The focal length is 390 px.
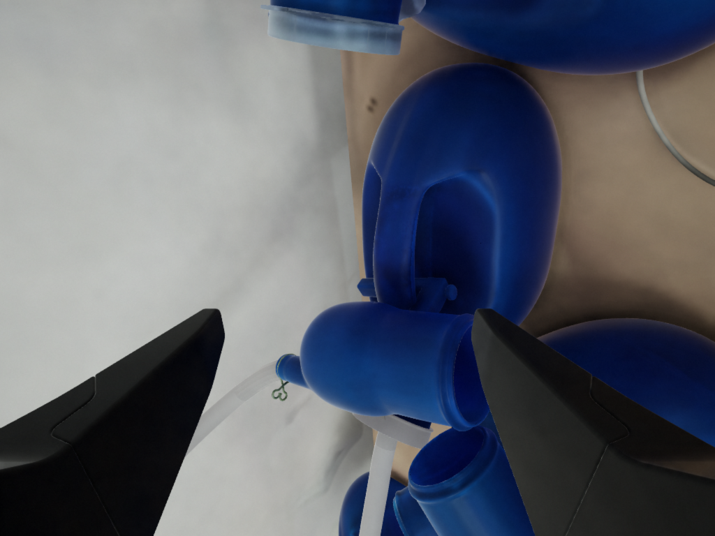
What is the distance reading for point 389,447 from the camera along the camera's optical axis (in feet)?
0.954

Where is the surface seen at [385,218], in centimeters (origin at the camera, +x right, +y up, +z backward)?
(1.7, 3.0, -24.1)

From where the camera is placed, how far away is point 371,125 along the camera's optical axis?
0.373 metres

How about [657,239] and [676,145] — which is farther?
[657,239]

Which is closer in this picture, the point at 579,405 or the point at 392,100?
the point at 579,405

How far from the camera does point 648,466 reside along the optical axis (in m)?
0.051

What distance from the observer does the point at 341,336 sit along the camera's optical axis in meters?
0.219

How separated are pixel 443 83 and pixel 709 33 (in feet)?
0.415

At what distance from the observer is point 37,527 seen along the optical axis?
53mm

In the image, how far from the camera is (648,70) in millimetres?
233

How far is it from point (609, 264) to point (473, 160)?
0.144 metres

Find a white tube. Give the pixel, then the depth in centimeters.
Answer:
[385,449], 29.0 centimeters

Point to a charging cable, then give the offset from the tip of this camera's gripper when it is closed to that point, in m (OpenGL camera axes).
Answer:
(649, 110), offset (0.181, 0.112, -0.129)

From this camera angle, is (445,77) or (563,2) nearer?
(563,2)

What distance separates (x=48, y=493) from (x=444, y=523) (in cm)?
20.0

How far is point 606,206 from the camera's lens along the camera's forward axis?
27.3 centimetres

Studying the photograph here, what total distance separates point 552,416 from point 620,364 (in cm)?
21.4

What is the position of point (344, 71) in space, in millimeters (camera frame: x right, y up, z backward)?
(-12, 186, -370)

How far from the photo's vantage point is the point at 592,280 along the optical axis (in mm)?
296
